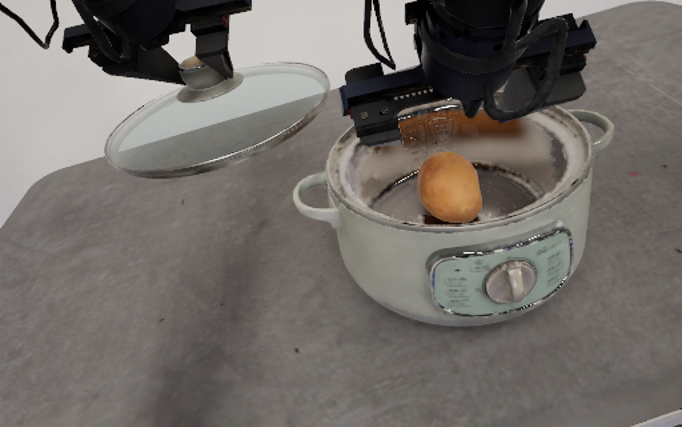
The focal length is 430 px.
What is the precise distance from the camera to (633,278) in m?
0.406

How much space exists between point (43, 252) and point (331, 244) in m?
0.462

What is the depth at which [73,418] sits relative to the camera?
1.359 ft

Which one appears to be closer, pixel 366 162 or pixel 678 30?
pixel 366 162

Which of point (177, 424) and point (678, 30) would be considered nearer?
point (177, 424)

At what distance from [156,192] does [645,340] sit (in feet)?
2.276

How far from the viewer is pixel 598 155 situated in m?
0.558

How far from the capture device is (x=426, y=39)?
235 mm

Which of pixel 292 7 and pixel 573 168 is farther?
pixel 292 7

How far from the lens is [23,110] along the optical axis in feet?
2.670

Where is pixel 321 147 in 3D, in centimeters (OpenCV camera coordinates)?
(-3.3, -11.3, 72.9)

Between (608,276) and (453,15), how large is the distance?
33.1 cm

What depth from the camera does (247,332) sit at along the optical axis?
17.77 inches

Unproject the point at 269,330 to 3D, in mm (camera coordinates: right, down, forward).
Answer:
(-75, 123, 448)

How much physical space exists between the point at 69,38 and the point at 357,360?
0.376 meters

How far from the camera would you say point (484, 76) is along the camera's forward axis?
0.786 feet

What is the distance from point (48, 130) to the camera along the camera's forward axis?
0.845m
